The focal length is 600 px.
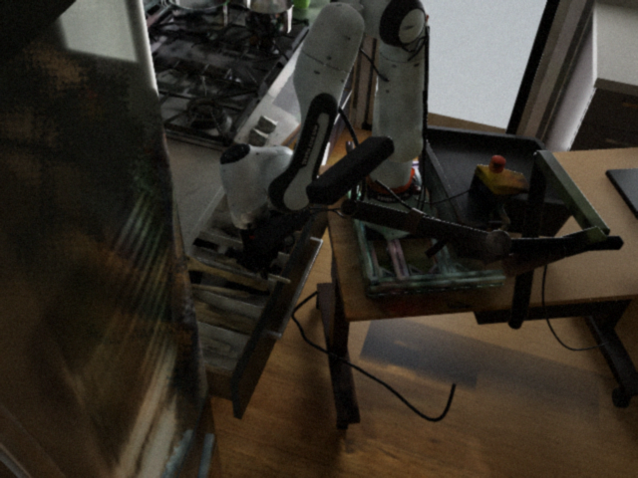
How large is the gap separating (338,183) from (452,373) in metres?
1.626

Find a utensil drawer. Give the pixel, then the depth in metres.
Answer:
[242,374], 1.286 metres

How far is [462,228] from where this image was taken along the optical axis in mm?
954

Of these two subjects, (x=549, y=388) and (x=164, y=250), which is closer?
(x=164, y=250)

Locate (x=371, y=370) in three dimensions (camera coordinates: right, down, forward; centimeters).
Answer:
(19.9, 50.1, 228.3)

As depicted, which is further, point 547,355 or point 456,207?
point 547,355

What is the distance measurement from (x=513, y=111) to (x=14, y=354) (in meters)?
1.623

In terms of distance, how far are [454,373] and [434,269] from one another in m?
0.821

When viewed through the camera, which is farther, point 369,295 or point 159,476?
point 369,295

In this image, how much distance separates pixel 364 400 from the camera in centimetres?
219.5

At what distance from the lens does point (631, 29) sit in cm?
235.3

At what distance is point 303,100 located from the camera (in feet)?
3.919

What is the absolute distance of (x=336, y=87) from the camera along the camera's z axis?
47.19 inches

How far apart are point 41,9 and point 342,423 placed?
5.642ft

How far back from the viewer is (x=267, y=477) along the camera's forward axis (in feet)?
6.515

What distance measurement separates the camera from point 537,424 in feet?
7.094

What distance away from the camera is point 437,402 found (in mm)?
2204

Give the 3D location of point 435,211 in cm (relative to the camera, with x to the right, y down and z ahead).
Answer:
(33.6, -7.9, 174.2)
